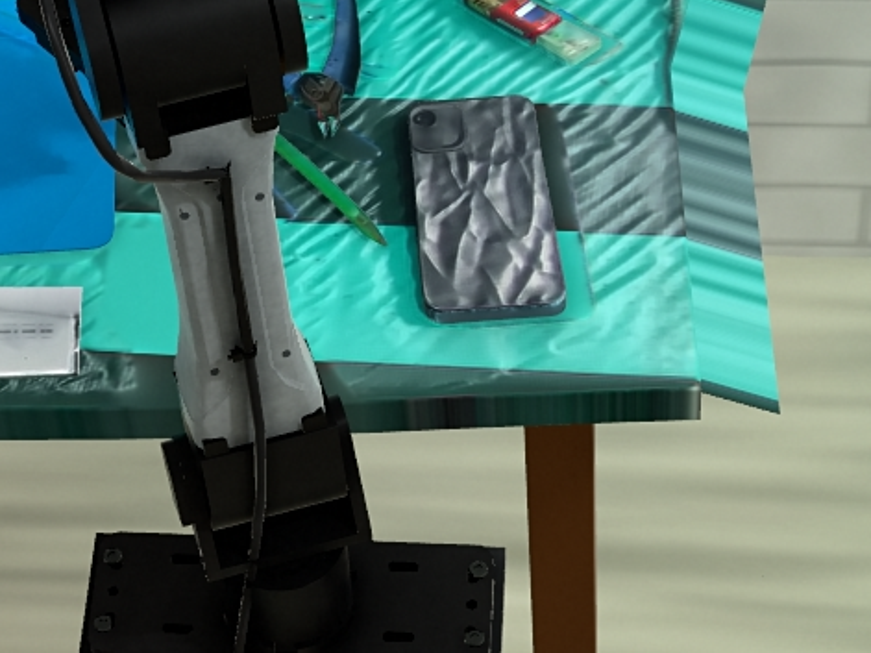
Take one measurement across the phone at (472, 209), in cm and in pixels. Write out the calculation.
Real size ≈ 7.4 cm
Opposite edges: (416, 213), (550, 204)
Size in pixels = √((550 - 416)² + (213 - 204)²) = 134 px
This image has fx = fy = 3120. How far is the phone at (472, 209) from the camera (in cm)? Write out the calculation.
Depth = focal length × real size / size in pixels = 3120 × 7.4 / 134 = 172.3 cm
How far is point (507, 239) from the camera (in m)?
1.695
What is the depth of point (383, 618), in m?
1.544
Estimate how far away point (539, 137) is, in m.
1.740
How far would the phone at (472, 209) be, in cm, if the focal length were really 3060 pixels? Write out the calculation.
Depth = focal length × real size / size in pixels = 3060 × 7.4 / 134 = 169.0 cm
